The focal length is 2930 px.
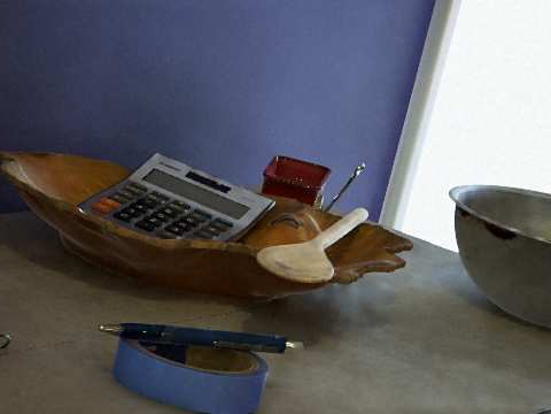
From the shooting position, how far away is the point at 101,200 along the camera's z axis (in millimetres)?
2122

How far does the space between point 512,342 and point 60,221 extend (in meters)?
0.358

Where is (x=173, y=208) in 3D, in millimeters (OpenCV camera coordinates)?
(-74, 1, 2148)

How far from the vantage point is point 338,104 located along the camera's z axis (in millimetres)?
2677

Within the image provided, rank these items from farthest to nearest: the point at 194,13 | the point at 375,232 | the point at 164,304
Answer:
the point at 194,13, the point at 375,232, the point at 164,304

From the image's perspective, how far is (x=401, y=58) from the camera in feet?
9.073

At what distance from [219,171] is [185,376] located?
0.742 m

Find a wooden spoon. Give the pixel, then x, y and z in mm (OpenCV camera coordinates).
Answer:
(282,262), at (5, 38, 1989)

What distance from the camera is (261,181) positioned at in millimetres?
2590

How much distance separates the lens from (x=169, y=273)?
205.7cm

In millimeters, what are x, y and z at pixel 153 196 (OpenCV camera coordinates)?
(-90, -8, 2160)

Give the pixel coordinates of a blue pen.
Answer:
(192, 339)

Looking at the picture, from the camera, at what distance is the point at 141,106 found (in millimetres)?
2363

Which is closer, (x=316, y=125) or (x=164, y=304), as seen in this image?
(x=164, y=304)

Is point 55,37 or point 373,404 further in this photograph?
point 55,37

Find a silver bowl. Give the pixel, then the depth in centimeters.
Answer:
(509, 244), 219.4 centimeters

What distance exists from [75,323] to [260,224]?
29.0cm

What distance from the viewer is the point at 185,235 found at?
2.111m

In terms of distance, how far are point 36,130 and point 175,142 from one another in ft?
0.724

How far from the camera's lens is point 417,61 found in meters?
2.799
